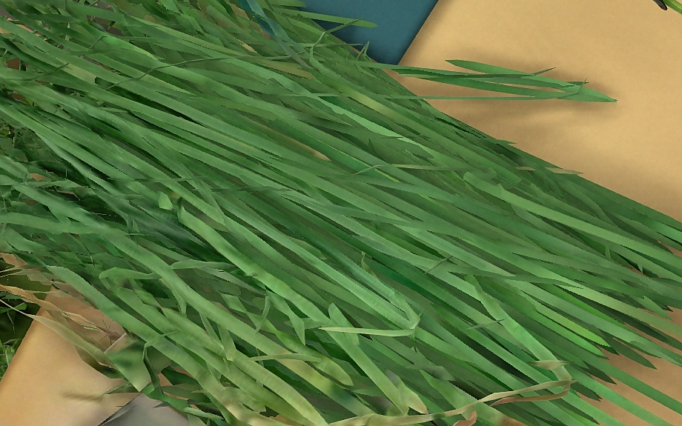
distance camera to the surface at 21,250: 1063 millimetres
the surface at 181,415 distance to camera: 1060 millimetres
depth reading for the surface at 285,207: 1016 millimetres
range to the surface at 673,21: 1099 millimetres
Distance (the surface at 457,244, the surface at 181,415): 174 millimetres
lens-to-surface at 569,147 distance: 1085 millimetres
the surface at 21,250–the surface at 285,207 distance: 150 millimetres
